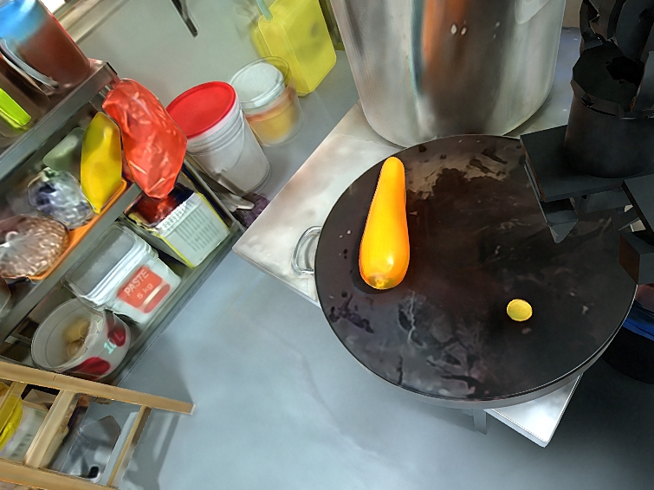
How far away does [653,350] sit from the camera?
828 millimetres

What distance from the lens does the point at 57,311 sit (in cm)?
138.3

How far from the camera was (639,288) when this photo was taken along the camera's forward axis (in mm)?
830

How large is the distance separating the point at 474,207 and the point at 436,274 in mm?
102

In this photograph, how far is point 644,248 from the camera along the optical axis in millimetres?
242

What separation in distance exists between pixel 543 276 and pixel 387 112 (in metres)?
0.311

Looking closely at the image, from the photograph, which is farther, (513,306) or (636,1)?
(513,306)

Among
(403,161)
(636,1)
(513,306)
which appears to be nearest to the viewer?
(636,1)

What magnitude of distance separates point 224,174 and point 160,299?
21.34 inches

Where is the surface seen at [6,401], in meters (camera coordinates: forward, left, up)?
(1.048, 0.796, -0.388)

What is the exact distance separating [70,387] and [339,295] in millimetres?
821

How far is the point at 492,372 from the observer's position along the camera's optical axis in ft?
1.347

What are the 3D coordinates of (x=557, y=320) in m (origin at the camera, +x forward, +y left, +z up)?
(0.418, -0.229, -0.075)

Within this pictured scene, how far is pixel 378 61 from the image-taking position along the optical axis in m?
0.535

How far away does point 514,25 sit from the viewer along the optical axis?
0.470m

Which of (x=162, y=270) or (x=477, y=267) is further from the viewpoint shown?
(x=162, y=270)

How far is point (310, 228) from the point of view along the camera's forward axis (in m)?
0.599
